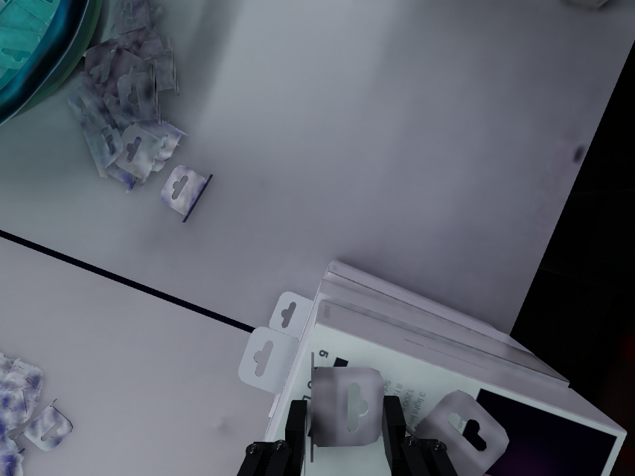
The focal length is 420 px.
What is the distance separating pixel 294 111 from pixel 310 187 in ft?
0.232

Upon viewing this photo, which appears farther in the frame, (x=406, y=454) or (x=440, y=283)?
(x=440, y=283)

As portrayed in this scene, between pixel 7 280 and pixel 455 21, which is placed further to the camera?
pixel 7 280

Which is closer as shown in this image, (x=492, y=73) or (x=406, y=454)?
(x=406, y=454)

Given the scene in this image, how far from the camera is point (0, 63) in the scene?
0.389 m

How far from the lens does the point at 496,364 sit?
0.240 m

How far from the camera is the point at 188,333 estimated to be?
0.410 meters

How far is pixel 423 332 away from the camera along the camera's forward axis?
0.249 metres

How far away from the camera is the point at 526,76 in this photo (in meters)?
0.378

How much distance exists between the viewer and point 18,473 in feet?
1.386

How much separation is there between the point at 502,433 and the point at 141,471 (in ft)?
1.211

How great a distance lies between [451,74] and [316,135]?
137 millimetres

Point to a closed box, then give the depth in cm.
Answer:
[501, 354], 25.5 cm

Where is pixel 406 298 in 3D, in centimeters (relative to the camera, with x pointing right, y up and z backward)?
(6.8, -4.6, -31.6)

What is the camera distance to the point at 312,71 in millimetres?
388

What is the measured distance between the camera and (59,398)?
42.1 cm

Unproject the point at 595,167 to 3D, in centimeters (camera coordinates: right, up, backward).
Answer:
(59.6, 15.1, -87.4)
